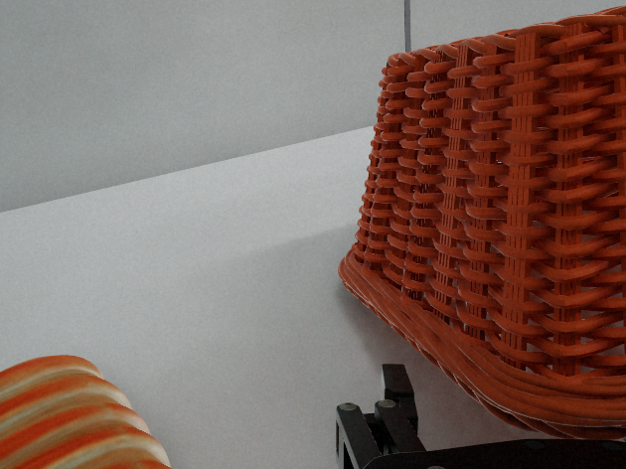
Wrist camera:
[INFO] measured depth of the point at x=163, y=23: 406 mm
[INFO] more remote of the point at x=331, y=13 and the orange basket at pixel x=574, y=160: the point at x=331, y=13
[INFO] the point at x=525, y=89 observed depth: 177 mm
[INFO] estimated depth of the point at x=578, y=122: 165 mm
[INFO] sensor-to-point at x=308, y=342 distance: 296 mm
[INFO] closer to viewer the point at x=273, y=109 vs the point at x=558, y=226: the point at x=558, y=226
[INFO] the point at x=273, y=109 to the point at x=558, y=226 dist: 312 mm
